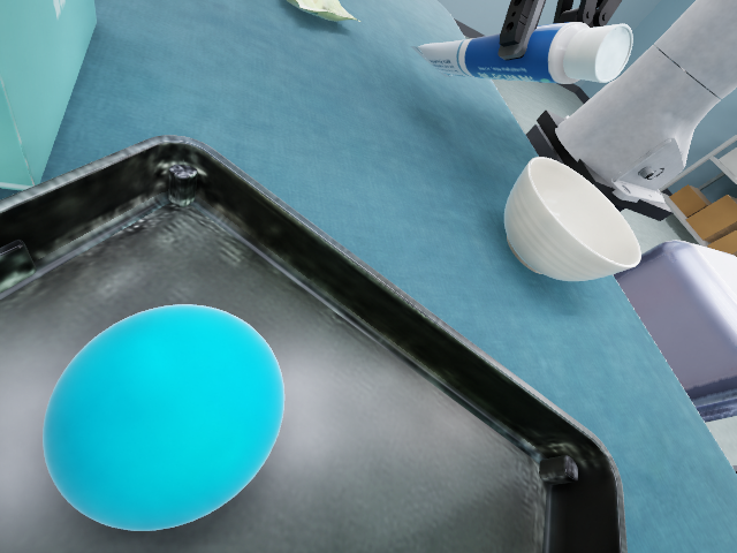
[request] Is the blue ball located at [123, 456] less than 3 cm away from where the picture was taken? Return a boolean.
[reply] False
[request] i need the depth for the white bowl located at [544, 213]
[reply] I'd say 26.0 cm.
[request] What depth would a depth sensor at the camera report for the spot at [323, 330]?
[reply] 18.7 cm or so.
